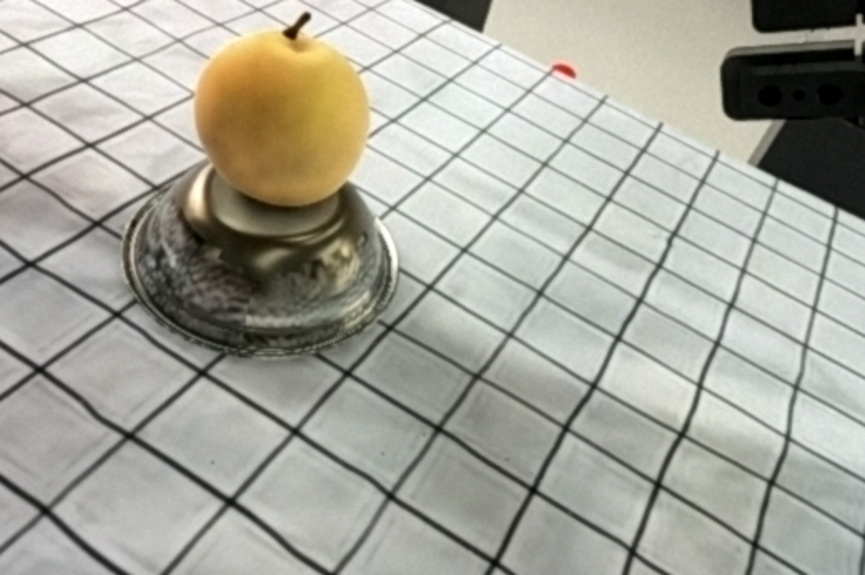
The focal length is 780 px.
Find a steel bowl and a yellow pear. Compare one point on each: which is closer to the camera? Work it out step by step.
Steel bowl: at (173, 263), depth ~ 34.4 cm
Yellow pear: at (266, 85), depth ~ 31.3 cm
Depths: 31.3 < 34.4
Closer: yellow pear
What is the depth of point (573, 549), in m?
0.318
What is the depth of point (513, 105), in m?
0.566
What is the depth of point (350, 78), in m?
0.335
